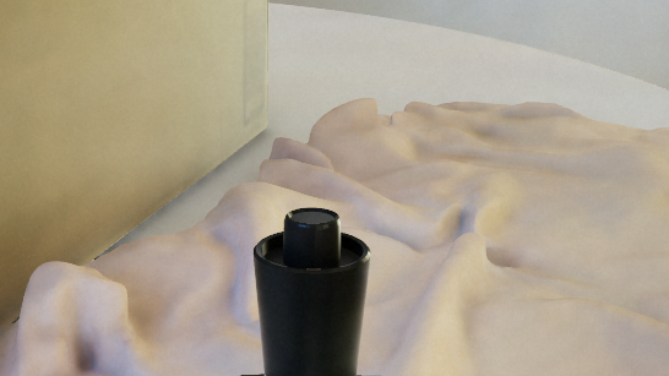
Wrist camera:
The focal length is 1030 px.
Prompt: Estimate the true distance between the spot at (x=224, y=289) and the spot at (x=227, y=337). Tell me briefly.
Response: They're about 49 millimeters apart.

Prompt: From where this photo was taken, how far away is the spot at (x=224, y=289)? Tell me briefly.
Response: Maybe 388 millimeters.

Prompt: Is the spot at (x=113, y=297) farther from the camera than the spot at (x=342, y=184)? Answer yes or no.
Response: No.

Prompt: Is the spot at (x=414, y=227) more remote from the camera than the spot at (x=227, y=337)? Answer yes or no.
Response: Yes.

Prompt: Compute the norm of the vector from the spot at (x=342, y=184) to the spot at (x=414, y=227). Tell me briefly.
Response: Approximately 49 millimeters.

Prompt: Is the spot at (x=153, y=334) in excess of 700 millimeters from the lens? Answer yes or no.
Response: No.

